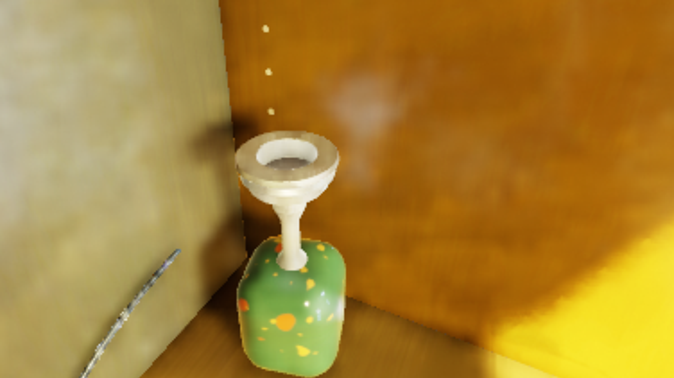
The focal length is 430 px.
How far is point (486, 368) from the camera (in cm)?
31.7
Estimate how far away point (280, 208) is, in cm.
26.6
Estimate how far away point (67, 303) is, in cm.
24.3
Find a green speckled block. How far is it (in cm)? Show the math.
Pixel: (300, 339)
Endpoints: (289, 131), (292, 374)
Apparent span = √((292 - 289)² + (374 - 131)²) = 243 px
Real span ≈ 16.9 cm
Depth = focal length × real span / apparent span = 430 × 16.9 / 243 = 29.9 cm
